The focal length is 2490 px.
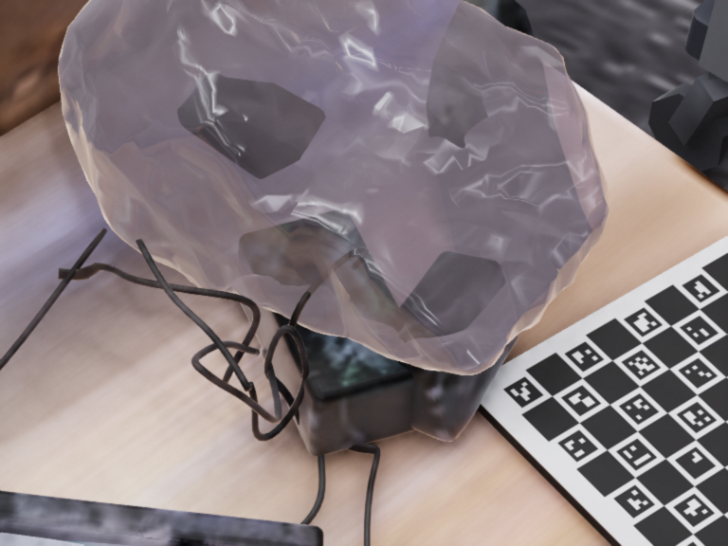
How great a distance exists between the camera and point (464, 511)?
1.156 m

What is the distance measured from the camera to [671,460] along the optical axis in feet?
3.862

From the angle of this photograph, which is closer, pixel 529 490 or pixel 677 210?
pixel 529 490

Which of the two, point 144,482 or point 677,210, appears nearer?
point 144,482

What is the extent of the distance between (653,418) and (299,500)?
17.7 centimetres

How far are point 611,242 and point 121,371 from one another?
26.5cm

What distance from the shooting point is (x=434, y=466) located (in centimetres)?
117.2

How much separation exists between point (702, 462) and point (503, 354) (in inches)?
4.25

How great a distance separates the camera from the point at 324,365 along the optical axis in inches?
45.16

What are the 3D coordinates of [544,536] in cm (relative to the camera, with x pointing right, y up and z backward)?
(8.3, -12.2, -115.0)

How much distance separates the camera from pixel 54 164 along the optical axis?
4.205ft

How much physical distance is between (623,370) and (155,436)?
0.754 ft

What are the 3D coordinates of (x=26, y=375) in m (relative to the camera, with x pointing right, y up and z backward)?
(-0.161, -0.049, -1.187)

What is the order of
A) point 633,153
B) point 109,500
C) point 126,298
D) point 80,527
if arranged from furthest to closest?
point 633,153 > point 126,298 > point 109,500 > point 80,527

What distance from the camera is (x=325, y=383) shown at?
1140 millimetres

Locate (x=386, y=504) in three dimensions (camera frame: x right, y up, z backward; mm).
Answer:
(10, -108, -1155)

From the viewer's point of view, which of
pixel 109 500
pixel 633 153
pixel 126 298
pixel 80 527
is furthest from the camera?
pixel 633 153

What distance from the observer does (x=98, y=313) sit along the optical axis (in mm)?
1217

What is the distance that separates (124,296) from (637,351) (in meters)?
0.253

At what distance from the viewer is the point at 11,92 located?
1.278 meters

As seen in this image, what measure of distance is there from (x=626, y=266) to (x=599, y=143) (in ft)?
0.289

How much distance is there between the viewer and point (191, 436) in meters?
1.172

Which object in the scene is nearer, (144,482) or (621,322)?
(144,482)
